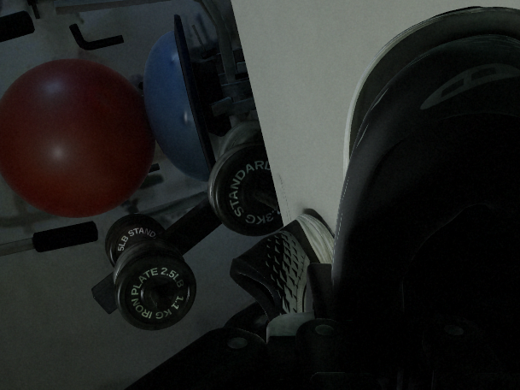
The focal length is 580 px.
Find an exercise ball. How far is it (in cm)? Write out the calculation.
Position in the image: (65, 128)
Opposite edges: (49, 61), (93, 215)
Span in the image = √((93 − 49)² + (215 − 61)²) = 160 px
Real span ≈ 54.8 cm
Depth = focal length × real span ÷ span in the image = 580 × 54.8 ÷ 160 = 198.7 cm
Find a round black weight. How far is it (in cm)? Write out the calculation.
Position in the image: (168, 293)
Opposite edges: (154, 238), (154, 330)
Span in the image = 330 − 238 = 92 px
Real span ≈ 15.2 cm
Depth = focal length × real span ÷ span in the image = 580 × 15.2 ÷ 92 = 95.8 cm
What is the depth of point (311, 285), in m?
0.15
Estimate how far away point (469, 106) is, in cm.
10.7
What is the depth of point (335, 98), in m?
0.49
